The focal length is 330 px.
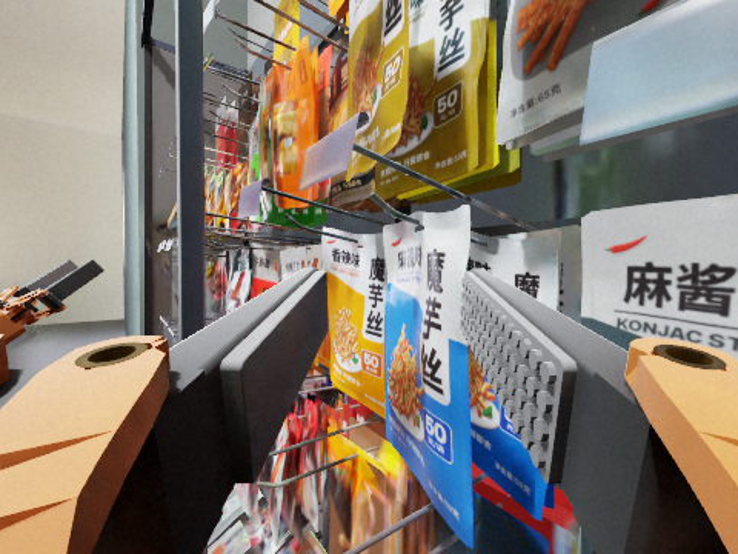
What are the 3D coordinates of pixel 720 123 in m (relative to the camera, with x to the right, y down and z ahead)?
(0.364, -0.158, 0.317)

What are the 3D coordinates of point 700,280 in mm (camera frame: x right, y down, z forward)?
(169, 2, 157)

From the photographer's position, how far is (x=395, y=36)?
0.293 metres

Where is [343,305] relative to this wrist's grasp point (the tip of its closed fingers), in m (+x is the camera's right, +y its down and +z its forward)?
(-0.046, 0.038, 0.427)

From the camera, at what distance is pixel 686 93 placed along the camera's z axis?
0.265 feet

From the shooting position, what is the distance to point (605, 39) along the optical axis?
0.332ft

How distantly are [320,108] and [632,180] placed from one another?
0.461 m

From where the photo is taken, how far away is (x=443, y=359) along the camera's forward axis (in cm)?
23.3

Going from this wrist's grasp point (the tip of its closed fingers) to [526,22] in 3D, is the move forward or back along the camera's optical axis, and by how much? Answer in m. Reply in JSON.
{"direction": "forward", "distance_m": 0.129}

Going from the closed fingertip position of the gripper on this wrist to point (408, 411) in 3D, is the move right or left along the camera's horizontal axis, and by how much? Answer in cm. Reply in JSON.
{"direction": "right", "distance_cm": 3.0}

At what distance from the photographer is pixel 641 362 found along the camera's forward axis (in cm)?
3.3

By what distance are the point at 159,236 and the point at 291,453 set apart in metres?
1.276

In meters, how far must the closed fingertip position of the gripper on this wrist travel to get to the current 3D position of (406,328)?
0.224

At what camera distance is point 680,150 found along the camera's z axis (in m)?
0.344

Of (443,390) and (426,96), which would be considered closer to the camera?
(443,390)

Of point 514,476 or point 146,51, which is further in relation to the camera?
point 146,51

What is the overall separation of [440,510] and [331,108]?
58.9 cm

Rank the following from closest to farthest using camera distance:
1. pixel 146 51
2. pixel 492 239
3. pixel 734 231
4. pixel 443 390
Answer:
pixel 734 231 < pixel 443 390 < pixel 492 239 < pixel 146 51

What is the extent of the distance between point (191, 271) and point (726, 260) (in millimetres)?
529

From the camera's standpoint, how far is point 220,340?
0.170 feet

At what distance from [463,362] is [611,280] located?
10.7cm

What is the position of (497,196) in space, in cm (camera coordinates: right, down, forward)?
(21.5, -13.3, 53.5)

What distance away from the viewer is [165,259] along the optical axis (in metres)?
1.524

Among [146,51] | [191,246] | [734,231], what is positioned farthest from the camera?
[146,51]

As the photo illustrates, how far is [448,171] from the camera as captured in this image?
0.345 metres

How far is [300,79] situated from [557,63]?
17.32 inches

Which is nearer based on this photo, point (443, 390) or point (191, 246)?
point (443, 390)
